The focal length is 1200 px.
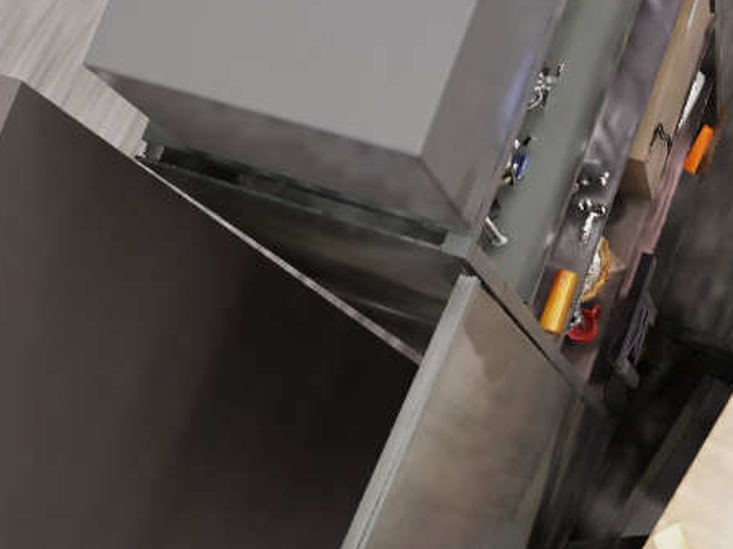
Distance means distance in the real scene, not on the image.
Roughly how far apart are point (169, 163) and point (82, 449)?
16.68 inches

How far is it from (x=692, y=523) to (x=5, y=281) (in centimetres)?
126.0

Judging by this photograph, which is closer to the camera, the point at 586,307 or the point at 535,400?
the point at 535,400

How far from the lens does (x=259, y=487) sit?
2277mm

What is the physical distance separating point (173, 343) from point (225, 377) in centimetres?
21.9

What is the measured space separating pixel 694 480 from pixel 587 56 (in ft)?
2.568

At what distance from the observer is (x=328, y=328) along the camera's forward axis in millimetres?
2363

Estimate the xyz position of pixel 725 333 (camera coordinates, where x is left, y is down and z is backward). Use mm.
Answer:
(-919, 151, -3082)

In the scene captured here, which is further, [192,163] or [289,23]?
[192,163]

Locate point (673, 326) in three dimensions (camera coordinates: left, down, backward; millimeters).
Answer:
(-792, 136, -3111)

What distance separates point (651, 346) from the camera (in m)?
3.114

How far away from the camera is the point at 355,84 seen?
1167mm

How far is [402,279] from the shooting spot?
1706 mm

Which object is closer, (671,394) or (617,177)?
(617,177)

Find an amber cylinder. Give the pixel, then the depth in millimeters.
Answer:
(550, 317), 2039 millimeters

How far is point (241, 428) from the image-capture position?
6.954ft

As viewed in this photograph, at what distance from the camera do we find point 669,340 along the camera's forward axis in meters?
3.106

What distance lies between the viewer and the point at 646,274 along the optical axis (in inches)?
96.73
